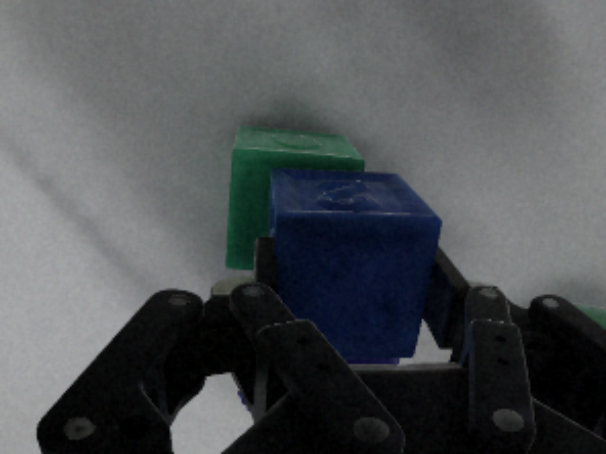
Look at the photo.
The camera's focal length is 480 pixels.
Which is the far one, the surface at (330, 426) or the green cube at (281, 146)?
The green cube at (281, 146)

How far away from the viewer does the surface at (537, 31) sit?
22.9 cm

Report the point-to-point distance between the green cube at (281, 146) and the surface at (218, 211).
6.8 cm

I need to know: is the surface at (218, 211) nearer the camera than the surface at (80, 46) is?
No

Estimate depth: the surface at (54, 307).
27.1 cm

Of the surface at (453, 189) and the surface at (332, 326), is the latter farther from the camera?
No

